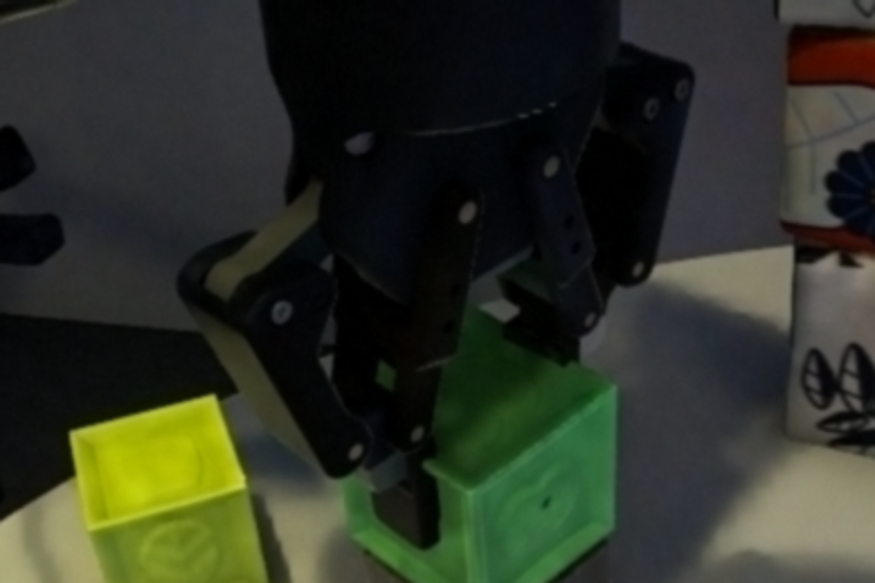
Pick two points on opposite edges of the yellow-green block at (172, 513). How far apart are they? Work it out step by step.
Actual size ≈ 5.3 cm
Edge pixels: (90, 535), (249, 494)
Size in the image = √((249 - 90)² + (535 - 494)²) = 164 px
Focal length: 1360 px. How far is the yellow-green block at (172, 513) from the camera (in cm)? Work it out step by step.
Depth = focal length × actual size / size in the image = 1360 × 5.3 / 164 = 44.0 cm
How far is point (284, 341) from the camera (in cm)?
28.0
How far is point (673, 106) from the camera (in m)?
0.331
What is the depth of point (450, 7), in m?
0.246
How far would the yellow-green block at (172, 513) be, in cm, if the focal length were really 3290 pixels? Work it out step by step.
Depth = focal length × actual size / size in the image = 3290 × 5.3 / 164 = 106.3 cm
